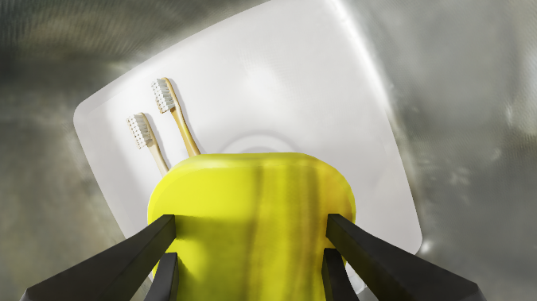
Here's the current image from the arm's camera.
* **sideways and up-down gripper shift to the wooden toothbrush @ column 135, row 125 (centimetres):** left: 9; up: 0
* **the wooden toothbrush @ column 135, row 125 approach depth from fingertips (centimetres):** 10
